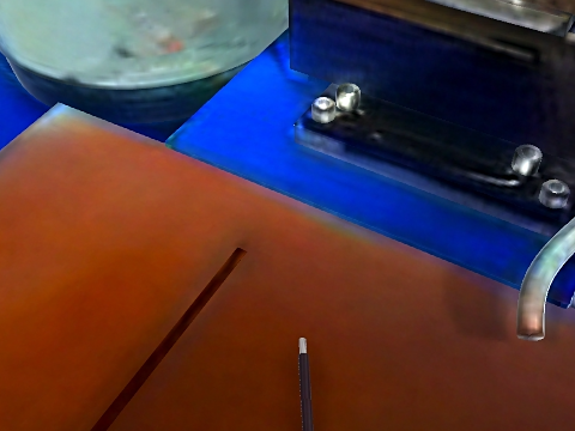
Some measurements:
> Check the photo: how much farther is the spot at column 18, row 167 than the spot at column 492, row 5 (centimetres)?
6.5
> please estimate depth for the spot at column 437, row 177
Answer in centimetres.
30.8
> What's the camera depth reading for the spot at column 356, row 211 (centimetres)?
31.0
